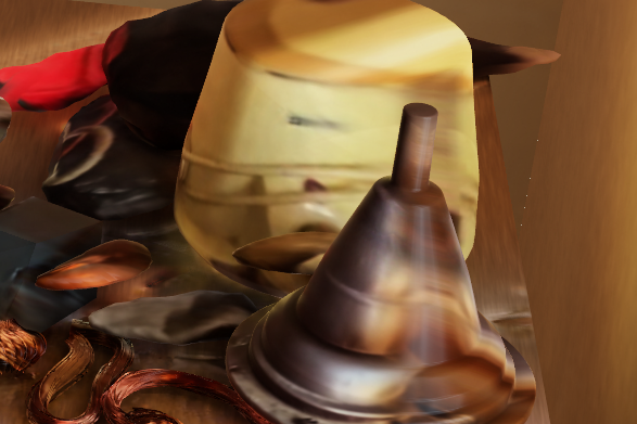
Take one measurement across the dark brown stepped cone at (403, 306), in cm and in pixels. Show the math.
Real span ≈ 16.9 cm
Edge pixels: (327, 249), (533, 405)
Span in the image = √((533 - 327)² + (405 - 249)²) = 258 px
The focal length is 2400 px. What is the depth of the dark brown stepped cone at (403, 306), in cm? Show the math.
Depth = focal length × real span / span in the image = 2400 × 16.9 / 258 = 157.2 cm
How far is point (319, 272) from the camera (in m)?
1.518
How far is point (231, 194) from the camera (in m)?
1.659
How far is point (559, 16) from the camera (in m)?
2.735
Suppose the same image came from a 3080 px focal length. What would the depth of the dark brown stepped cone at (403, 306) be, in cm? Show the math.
Depth = focal length × real span / span in the image = 3080 × 16.9 / 258 = 201.8 cm
